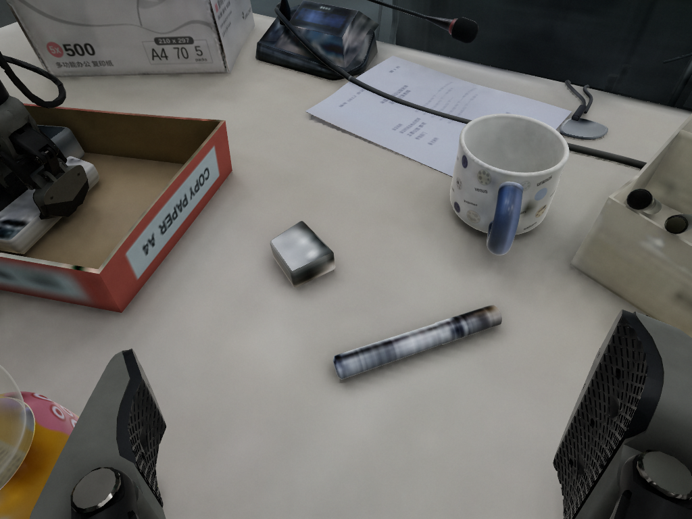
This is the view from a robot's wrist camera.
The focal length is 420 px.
What's the range from the camera to the white mug at (486,183)? Tell me briefly.
Answer:
0.374 meters or so.
Pick the nearer of the grey rounded disc at (587,127) and the small rounded block at (305,259). Tell me briefly.
Answer:
The small rounded block is nearer.
Can you tell if the black marker at (646,201) is more than 0.75 meters away from the camera?
Answer:
no
Which is the more faraway one, the black pen at (678,222) or the white paper sheet at (435,143)? Tell me briefly.
Answer:
Probably the white paper sheet.
